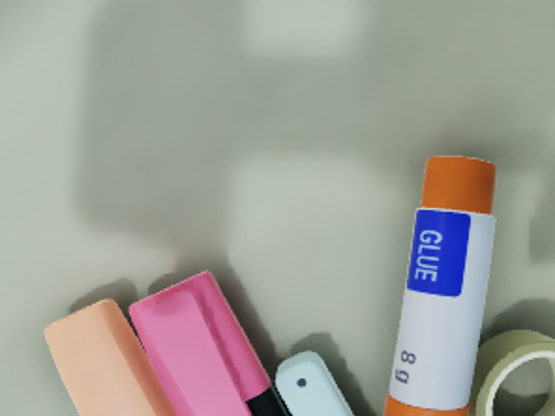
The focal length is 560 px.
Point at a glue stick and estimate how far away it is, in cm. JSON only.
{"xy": [452, 261], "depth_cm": 12.6}
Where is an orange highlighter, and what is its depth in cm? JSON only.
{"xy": [102, 386], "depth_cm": 12.3}
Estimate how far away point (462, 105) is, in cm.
15.3
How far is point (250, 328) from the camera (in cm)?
14.2
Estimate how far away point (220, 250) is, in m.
0.145
